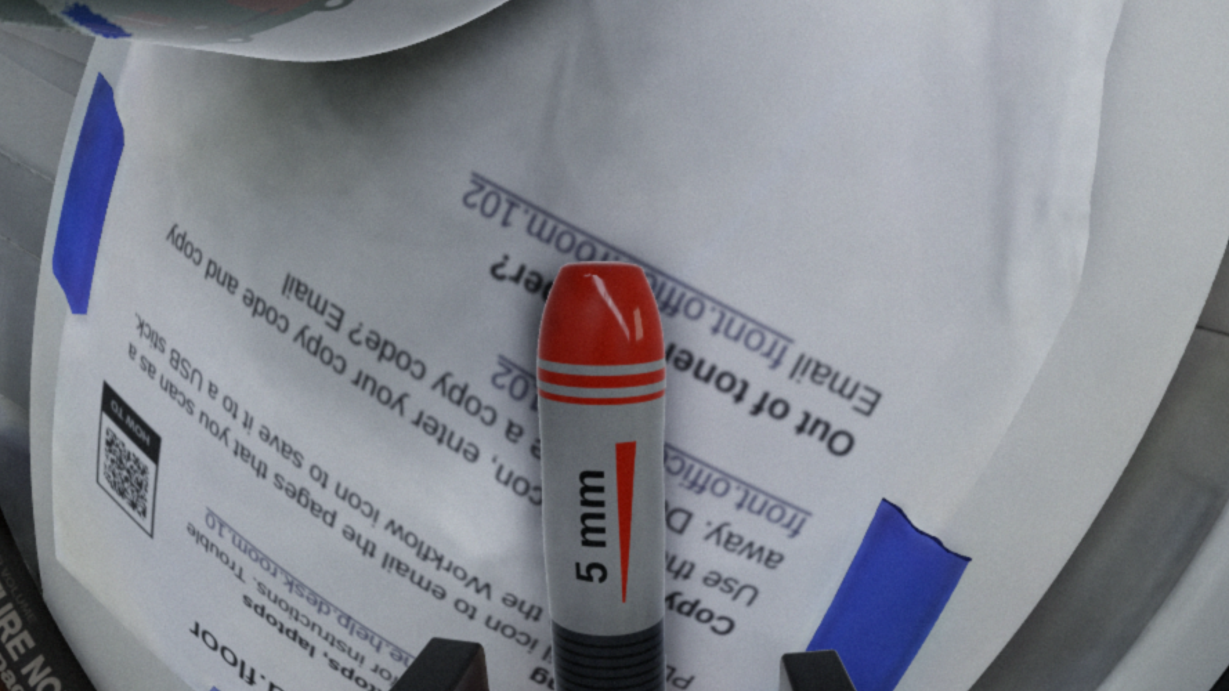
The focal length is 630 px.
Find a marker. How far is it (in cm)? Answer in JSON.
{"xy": [585, 318], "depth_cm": 9.2}
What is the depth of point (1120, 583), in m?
0.103
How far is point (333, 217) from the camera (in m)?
0.109
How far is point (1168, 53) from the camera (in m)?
0.095
